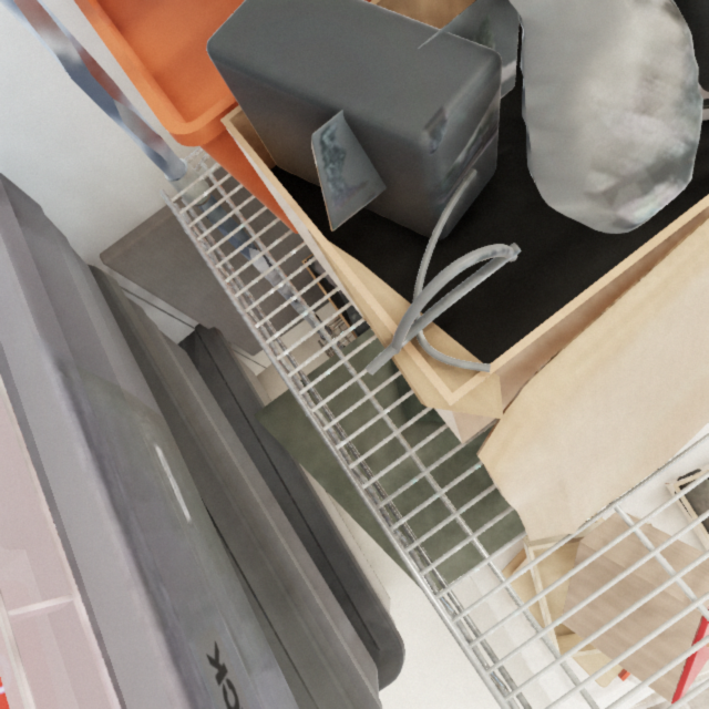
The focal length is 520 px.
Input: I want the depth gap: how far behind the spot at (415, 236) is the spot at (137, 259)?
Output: 38.7 centimetres
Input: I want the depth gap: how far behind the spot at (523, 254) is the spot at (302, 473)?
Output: 55.7 centimetres
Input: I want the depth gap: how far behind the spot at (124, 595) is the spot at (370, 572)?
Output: 70.5 centimetres
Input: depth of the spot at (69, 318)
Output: 47.0 centimetres
